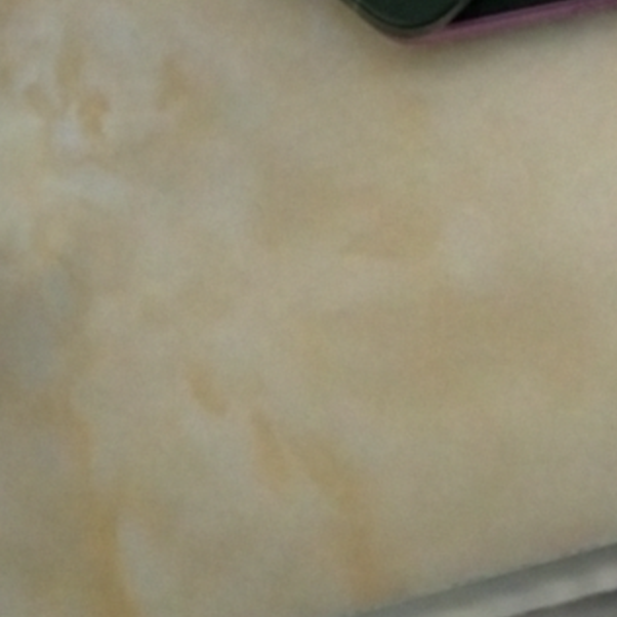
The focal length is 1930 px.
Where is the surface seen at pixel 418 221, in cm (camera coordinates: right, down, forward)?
(2.4, -1.9, 41.5)

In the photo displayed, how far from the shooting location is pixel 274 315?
1.347ft

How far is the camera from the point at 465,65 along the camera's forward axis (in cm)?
42.2

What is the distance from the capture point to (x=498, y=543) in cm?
40.2

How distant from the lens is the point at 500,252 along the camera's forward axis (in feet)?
1.358

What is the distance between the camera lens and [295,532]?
402mm

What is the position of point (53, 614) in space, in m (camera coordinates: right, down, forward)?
(-0.052, 0.062, 0.398)

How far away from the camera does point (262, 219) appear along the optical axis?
0.415 m

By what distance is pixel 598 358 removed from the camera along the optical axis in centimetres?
41.0

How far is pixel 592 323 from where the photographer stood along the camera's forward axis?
1.350ft

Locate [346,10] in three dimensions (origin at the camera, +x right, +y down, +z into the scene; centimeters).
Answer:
(0.8, -6.6, 42.4)

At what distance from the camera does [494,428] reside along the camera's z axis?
407 millimetres
